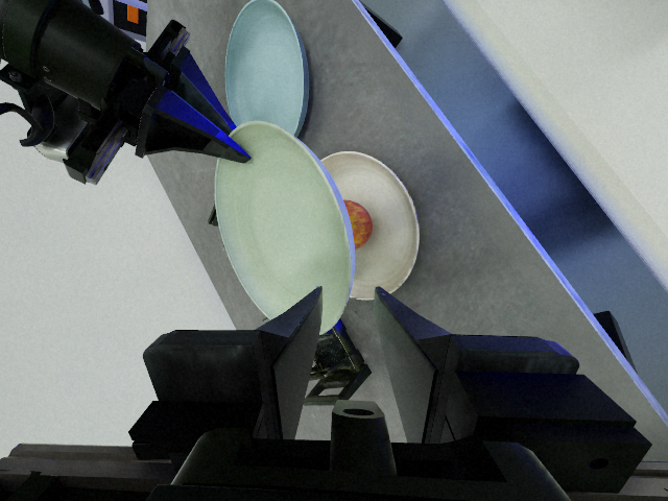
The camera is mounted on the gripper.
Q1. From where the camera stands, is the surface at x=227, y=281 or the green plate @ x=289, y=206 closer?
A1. The green plate @ x=289, y=206

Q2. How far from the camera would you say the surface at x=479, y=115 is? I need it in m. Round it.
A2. 0.82 metres

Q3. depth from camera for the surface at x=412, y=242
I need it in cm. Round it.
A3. 29 centimetres

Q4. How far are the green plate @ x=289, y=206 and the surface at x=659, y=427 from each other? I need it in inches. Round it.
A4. 14 inches

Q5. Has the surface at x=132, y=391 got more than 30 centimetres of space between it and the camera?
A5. Yes

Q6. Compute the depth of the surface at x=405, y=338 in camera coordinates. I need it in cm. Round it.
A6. 9 centimetres

